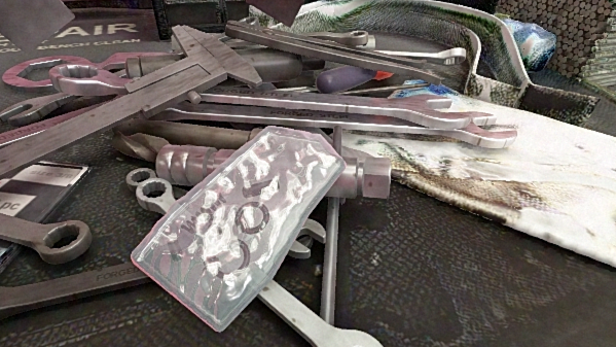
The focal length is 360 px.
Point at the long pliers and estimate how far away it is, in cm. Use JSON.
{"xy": [247, 33], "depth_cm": 24.8}
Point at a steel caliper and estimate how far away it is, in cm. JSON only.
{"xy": [185, 79], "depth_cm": 21.3}
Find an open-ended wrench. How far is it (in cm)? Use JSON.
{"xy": [400, 108], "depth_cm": 21.8}
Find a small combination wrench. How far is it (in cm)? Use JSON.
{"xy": [345, 344], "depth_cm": 11.9}
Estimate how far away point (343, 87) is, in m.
0.253
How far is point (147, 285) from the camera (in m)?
0.144
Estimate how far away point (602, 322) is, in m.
0.131
